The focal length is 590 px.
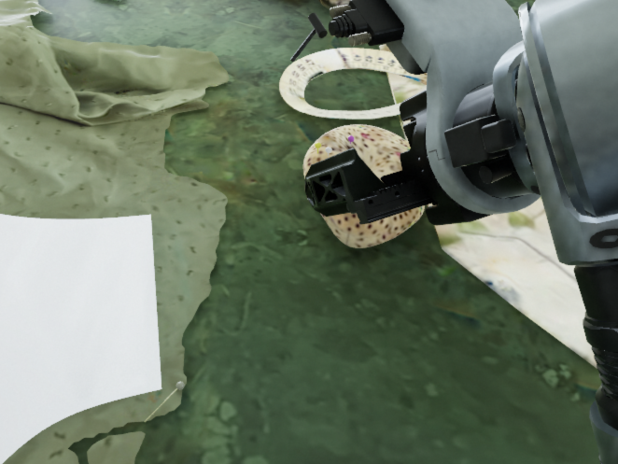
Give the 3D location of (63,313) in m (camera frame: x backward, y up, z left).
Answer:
(-0.300, -0.041, 0.124)

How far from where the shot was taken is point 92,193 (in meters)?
0.361

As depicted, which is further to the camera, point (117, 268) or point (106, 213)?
point (106, 213)

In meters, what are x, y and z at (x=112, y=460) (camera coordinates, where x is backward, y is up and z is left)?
(-0.254, -0.098, 0.084)

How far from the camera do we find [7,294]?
0.305m

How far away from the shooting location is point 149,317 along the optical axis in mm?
301

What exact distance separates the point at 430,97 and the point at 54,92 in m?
0.297

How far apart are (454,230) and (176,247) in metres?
0.166

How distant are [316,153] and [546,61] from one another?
237 millimetres

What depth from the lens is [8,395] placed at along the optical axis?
0.268 m

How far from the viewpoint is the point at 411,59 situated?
0.257 m

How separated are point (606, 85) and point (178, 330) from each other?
23.4 centimetres

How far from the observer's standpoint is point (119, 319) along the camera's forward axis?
0.299 meters

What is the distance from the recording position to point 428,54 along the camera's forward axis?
23.8 centimetres

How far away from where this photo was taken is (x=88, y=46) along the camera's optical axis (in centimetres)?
44.6

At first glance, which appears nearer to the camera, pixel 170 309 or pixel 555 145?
pixel 555 145
